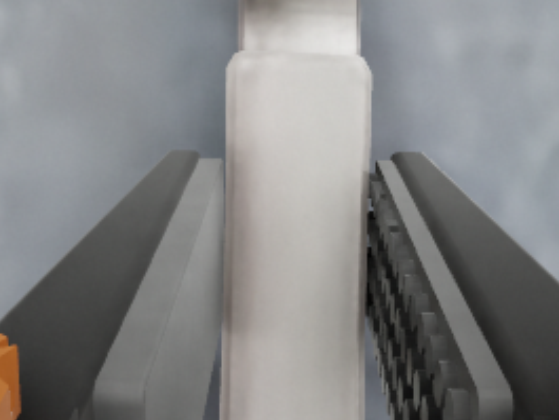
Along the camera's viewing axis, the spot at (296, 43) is 10.6 centimetres out.
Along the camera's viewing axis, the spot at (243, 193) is 10.4 centimetres out.
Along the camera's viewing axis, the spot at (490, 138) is 12.9 centimetres out.
